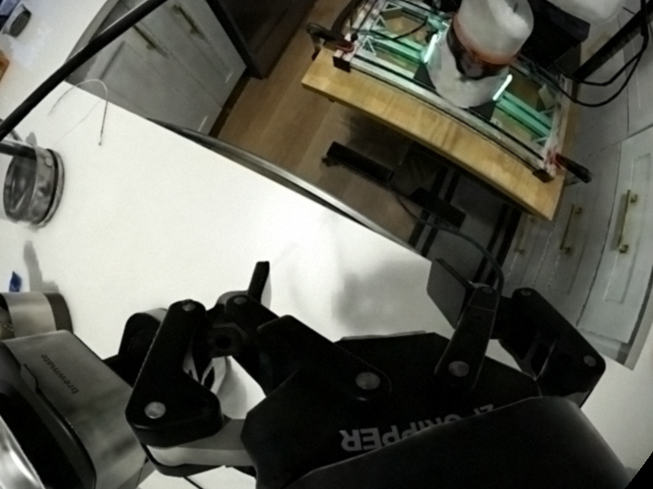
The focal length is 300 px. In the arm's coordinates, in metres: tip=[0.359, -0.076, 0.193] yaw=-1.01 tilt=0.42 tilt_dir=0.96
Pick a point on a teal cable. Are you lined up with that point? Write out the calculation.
Teal cable: pixel (473, 241)
Going straight down, the gripper lands at: (349, 257)
Gap right in the picture: about 0.220 m
Gap up in the picture: about 0.017 m
Picture right, in the arm's axes = (cos(yaw), sin(yaw)) = (cos(-1.01), sin(-1.01)) = (0.532, -0.847)
Picture up, in the arm's axes = (-sin(yaw), cos(yaw)) = (0.847, 0.532)
Move = gap right * picture right + gap up * picture up = 0.220 * (0.532, -0.847) + 0.017 * (0.847, 0.532) = (0.131, -0.177) m
Goal = tip + move = (0.359, -0.076) + (0.131, -0.177) = (0.490, -0.253) m
Length of the move = sqrt(0.131^2 + (-0.177)^2) = 0.220 m
Lined up (within 0.02 m)? 0.220 >= 0.02, so no
